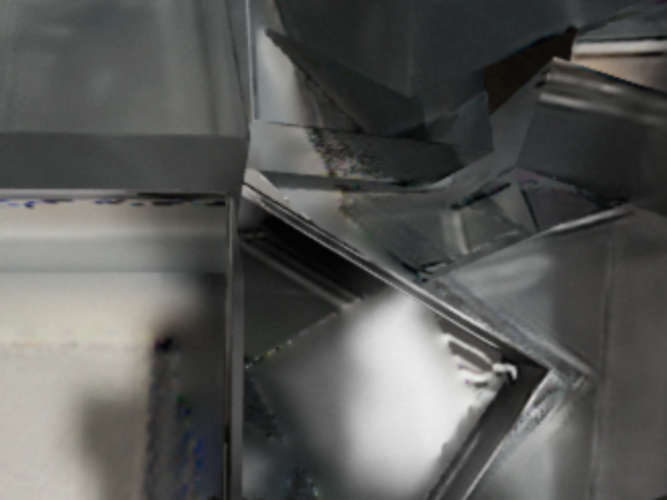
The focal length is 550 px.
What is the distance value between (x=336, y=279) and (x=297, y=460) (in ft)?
0.295

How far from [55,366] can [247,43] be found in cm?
17.0

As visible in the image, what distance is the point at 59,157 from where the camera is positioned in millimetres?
164

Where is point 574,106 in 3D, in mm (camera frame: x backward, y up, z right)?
(-261, 60, 101)

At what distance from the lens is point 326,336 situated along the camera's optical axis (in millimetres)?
267

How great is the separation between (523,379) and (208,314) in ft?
0.504

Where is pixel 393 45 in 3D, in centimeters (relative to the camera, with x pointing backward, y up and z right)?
(-22.1, 7.6, 2.0)

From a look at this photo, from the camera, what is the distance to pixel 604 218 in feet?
0.908

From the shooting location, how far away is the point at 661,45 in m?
0.270

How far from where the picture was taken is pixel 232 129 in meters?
0.205

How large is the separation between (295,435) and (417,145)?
15.2 cm

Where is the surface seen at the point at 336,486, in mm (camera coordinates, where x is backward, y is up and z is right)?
(-256, -114, -1)

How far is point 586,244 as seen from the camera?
0.902 feet

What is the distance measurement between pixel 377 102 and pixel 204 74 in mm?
107

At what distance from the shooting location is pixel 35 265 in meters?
0.123

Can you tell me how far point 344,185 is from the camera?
35.8cm

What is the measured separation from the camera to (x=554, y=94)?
26.1 centimetres
